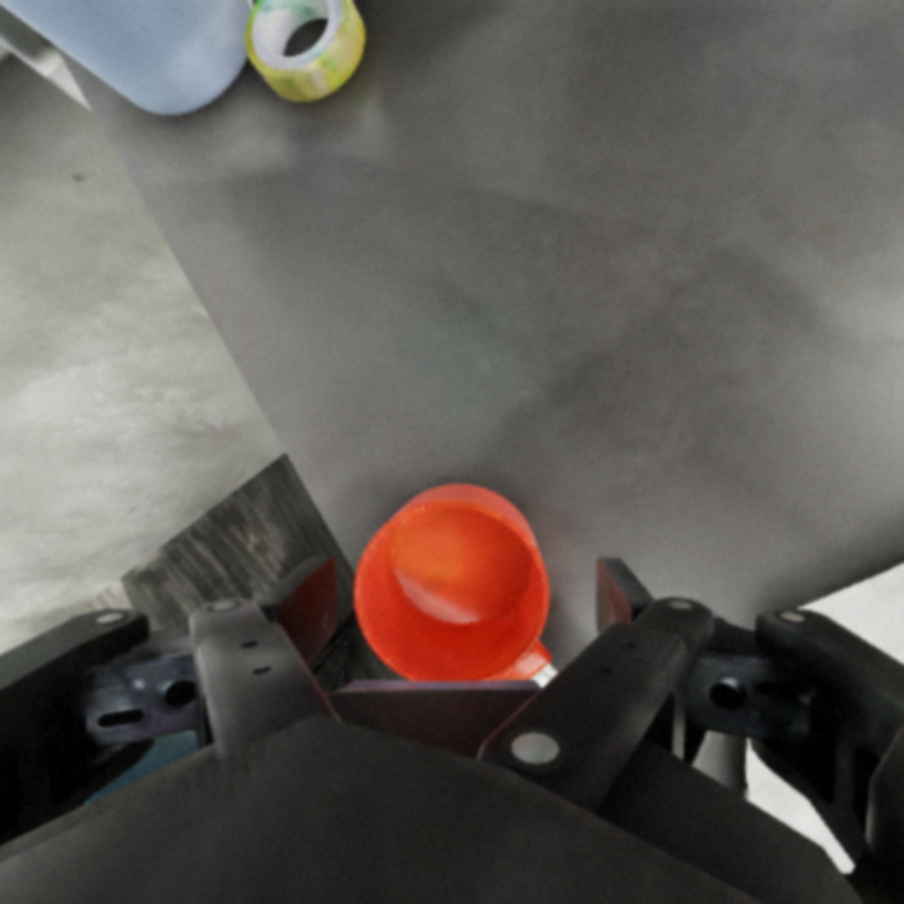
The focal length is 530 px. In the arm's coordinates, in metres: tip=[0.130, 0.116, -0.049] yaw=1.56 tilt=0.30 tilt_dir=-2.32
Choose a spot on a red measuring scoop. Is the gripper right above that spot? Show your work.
Red measuring scoop: pixel (417, 581)
Spot straight below the gripper: (482, 575)
Gap right in the image: about -0.021 m
Gap up in the image: about -0.001 m
Image right, in the arm's axes = (cos(yaw), sin(yaw)) = (cos(1.56), sin(1.56)) = (0.011, 1.000)
Image up, in the arm's axes = (-sin(yaw), cos(yaw)) = (-1.000, 0.011)
Move = gap right * image right + gap up * image up = -0.021 * (0.011, 1.000) + (-0.001) * (-1.000, 0.011) = (0.001, -0.021) m
Goal = tip + move = (0.130, 0.116) + (0.001, -0.021) = (0.131, 0.095) m
Length of the move = sqrt(0.001^2 + (-0.021)^2) = 0.021 m
Lined up (within 0.02 m)? 0.021 >= 0.02, so no
